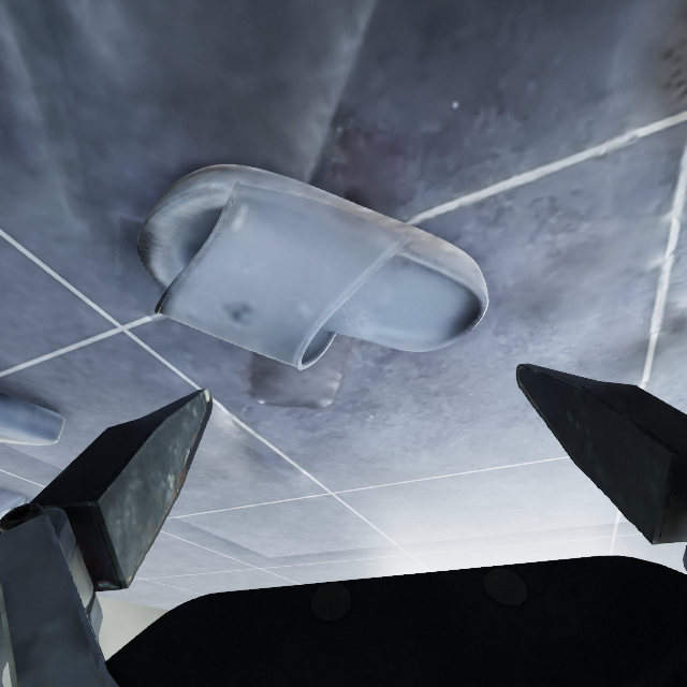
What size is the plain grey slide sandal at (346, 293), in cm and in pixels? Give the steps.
Physical size ≈ 22.6 cm
Endpoints: (147, 215), (460, 338)
Size in the image = √((460 - 147)² + (338 - 215)²) = 336 px
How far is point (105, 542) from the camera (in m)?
0.070
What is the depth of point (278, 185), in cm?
22.2
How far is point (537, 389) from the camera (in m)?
0.115
